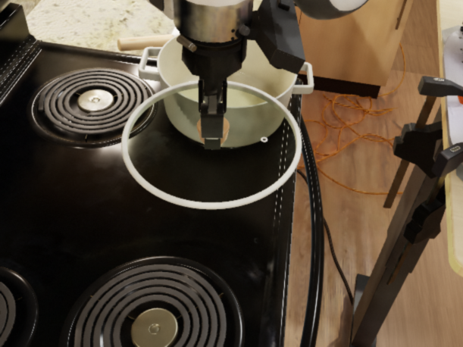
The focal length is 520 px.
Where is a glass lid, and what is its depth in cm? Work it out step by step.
Pixel: (254, 133)
Edge pixels: (121, 144), (301, 144)
Apparent size = 301 − 121 = 180 px
Physical size ≈ 24.4 cm
Depth = focal length × physical size ÷ apparent size = 520 × 24.4 ÷ 180 = 70.5 cm
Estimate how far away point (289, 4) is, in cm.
65.0
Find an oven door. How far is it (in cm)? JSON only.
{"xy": [315, 312], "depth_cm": 77.9}
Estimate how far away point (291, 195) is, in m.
0.850
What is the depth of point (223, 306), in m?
0.703
